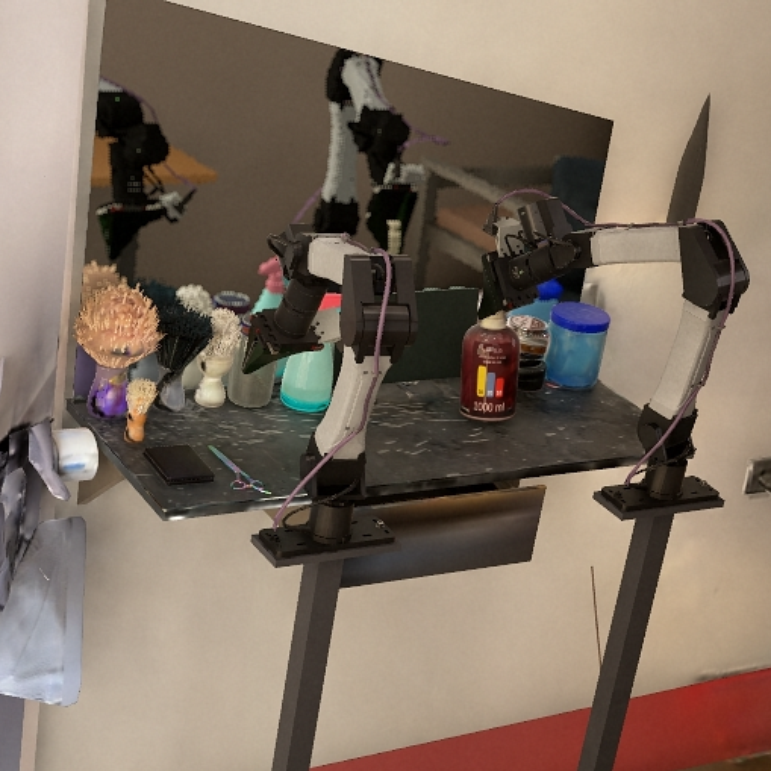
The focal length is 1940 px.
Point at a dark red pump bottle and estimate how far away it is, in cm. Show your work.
Pixel: (486, 347)
Edges: (462, 364), (519, 368)
Apparent size = sqrt((519 - 462)^2 + (368 - 364)^2) = 57 px
Physical size: about 9.8 cm
Depth = focal length * physical size / apparent size = 1940 * 9.8 / 57 = 333.5 cm
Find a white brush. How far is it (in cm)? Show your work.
Pixel: (214, 362)
Edges: (204, 405), (228, 310)
Apparent size = sqrt((228 - 204)^2 + (405 - 310)^2) = 98 px
Physical size: about 16.7 cm
Depth = focal length * physical size / apparent size = 1940 * 16.7 / 98 = 330.6 cm
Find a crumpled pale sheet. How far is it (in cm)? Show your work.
Pixel: (24, 647)
Edges: (21, 698), (56, 519)
Apparent size = sqrt((56 - 21)^2 + (698 - 519)^2) = 182 px
Physical size: about 29.0 cm
Depth = focal length * physical size / apparent size = 1940 * 29.0 / 182 = 309.1 cm
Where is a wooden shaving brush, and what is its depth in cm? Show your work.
Pixel: (146, 397)
Edges: (126, 440), (145, 378)
Apparent size = sqrt((145 - 126)^2 + (440 - 378)^2) = 65 px
Physical size: about 10.3 cm
Depth = focal length * physical size / apparent size = 1940 * 10.3 / 65 = 307.4 cm
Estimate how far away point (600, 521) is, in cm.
392.8
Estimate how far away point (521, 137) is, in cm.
342.1
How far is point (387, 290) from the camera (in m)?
2.602
